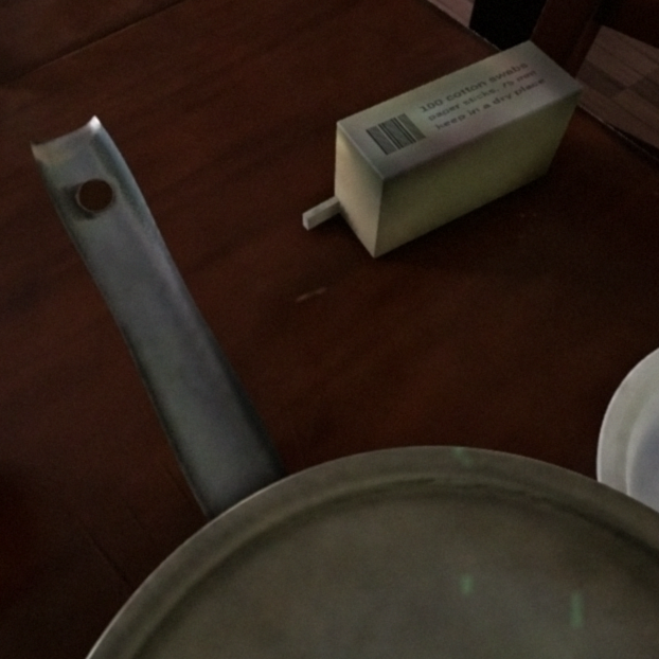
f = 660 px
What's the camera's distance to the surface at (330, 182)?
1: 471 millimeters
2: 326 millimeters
2
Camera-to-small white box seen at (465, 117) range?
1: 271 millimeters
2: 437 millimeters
1
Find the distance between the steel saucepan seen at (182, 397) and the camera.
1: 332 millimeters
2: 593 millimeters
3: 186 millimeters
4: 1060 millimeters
3
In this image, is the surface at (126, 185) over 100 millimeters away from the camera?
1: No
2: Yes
2
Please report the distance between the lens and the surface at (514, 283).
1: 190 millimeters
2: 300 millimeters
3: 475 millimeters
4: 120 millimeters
2
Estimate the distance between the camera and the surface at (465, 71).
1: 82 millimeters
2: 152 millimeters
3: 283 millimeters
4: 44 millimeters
3
